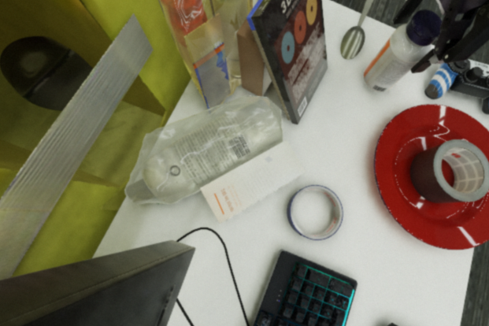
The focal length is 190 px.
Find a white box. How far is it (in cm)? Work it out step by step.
Pixel: (272, 169)
Opposite edges: (209, 206), (296, 157)
Apparent size = √((296 − 209)² + (206 − 157)²) = 100 px
True size ≈ 13.9 cm
Depth = focal length × true size ÷ apparent size = 190 × 13.9 ÷ 100 = 26.4 cm
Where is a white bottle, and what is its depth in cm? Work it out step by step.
Pixel: (395, 61)
Opposite edges: (382, 48), (407, 73)
Apparent size = √((407 − 382)² + (73 − 48)²) = 35 px
True size ≈ 6.0 cm
Depth = focal length × true size ÷ apparent size = 190 × 6.0 ÷ 35 = 32.6 cm
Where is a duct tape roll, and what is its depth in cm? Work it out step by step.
Pixel: (474, 164)
Opposite edges: (449, 140), (452, 203)
Apparent size = √((452 − 449)² + (203 − 140)²) = 63 px
True size ≈ 10.3 cm
Depth = focal length × true size ÷ apparent size = 190 × 10.3 ÷ 63 = 31.1 cm
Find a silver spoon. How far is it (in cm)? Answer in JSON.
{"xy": [350, 38], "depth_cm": 36.3}
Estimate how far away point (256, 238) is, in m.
0.303
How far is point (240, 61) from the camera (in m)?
0.280
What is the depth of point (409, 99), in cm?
37.0
